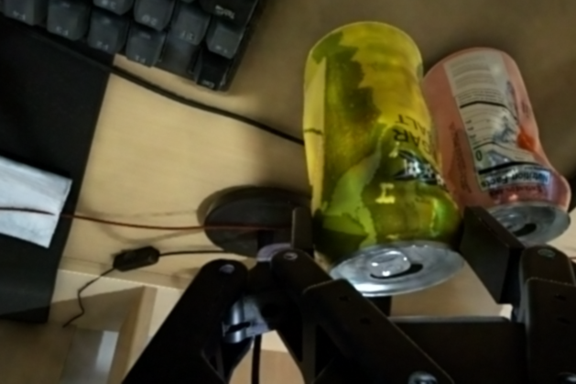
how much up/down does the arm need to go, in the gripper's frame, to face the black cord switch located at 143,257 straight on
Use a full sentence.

In the wrist camera image, the vertical offset of the black cord switch located at 143,257 from the gripper's pointing line is 164 mm down.

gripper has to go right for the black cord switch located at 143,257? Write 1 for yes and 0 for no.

0

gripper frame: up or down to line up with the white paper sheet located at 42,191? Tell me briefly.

You'd move down.

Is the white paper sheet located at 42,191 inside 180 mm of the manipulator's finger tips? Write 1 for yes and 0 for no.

0

